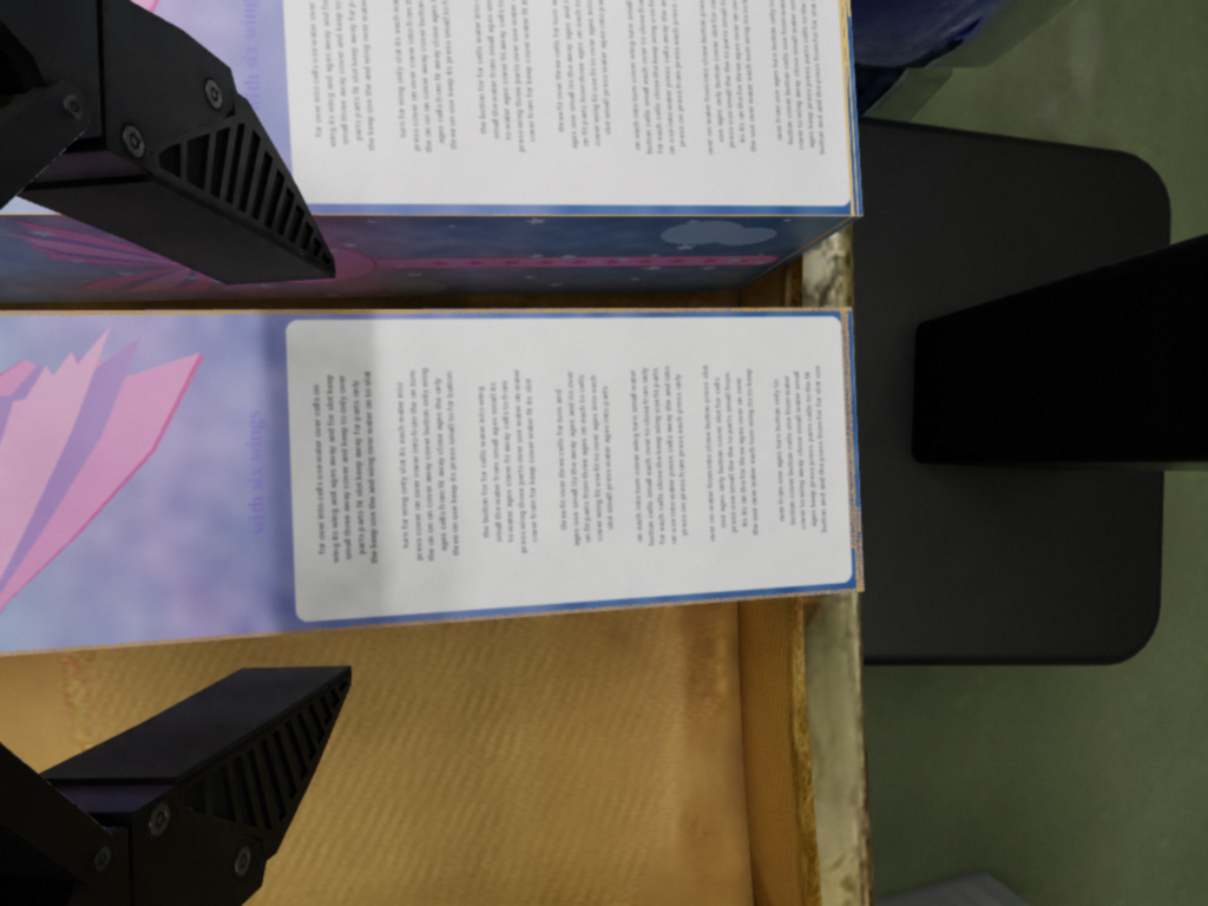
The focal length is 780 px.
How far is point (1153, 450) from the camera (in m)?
0.528
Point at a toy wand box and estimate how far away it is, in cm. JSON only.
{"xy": [551, 484], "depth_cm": 21.6}
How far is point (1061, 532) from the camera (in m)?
0.841
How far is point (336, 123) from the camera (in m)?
0.204
